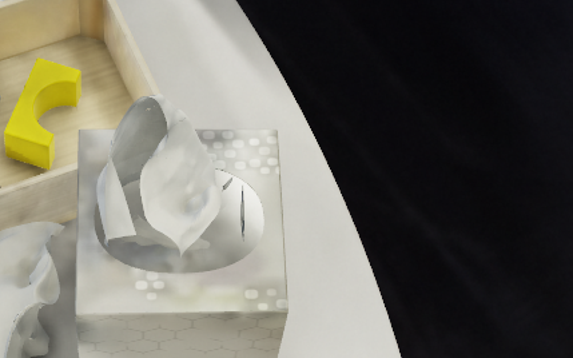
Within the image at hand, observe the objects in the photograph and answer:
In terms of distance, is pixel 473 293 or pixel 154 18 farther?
pixel 473 293

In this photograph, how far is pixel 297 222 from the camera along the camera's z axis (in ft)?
3.15

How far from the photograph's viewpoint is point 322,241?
3.133 ft

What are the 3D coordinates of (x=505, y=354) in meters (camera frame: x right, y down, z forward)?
(0.255, 0.205, 1.746)

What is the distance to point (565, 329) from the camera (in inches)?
69.62

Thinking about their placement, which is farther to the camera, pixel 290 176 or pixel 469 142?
pixel 469 142

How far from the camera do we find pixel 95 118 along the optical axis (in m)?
0.98

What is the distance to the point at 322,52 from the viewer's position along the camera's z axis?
1.93 m

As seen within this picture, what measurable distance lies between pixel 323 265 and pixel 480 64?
1.04 m

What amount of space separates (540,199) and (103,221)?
3.766ft

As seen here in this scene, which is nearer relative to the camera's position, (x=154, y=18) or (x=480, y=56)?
(x=154, y=18)

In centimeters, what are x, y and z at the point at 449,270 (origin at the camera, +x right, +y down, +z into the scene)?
(19.5, 11.0, 179.3)

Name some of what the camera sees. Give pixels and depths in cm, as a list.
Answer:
- yellow block (22, 138): 93.3 cm
- tissue (139, 147): 79.9 cm

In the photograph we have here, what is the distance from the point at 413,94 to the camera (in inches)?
75.17

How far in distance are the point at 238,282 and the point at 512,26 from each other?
1.25m

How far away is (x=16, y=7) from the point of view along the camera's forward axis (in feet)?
3.12

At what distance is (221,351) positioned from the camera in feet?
2.72

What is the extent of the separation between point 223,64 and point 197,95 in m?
0.03
